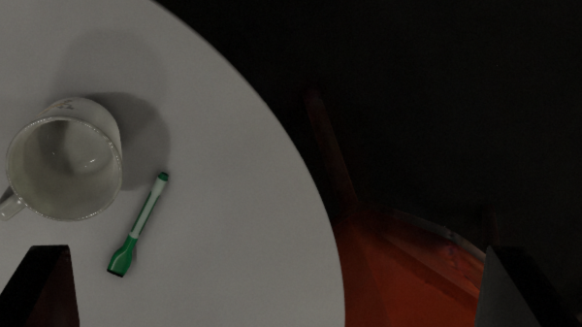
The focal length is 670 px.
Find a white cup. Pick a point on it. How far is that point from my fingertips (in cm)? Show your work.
Where the fingertips would meet: at (275, 253), depth ≈ 15.3 cm
White cup: at (65, 148), depth ≈ 62.5 cm
Forward = object depth − fingertip depth = 62.5 − 15.3 = 47.2 cm
Right of the fingertips ≈ -18.6 cm
Down from the fingertips ≈ -6.7 cm
Distance = √(forward² + right² + down²) = √(47.2² + (-18.6)² + (-6.7)²) = 51.2 cm
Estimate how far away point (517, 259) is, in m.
0.130
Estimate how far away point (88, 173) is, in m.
0.630
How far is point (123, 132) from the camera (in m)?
0.634
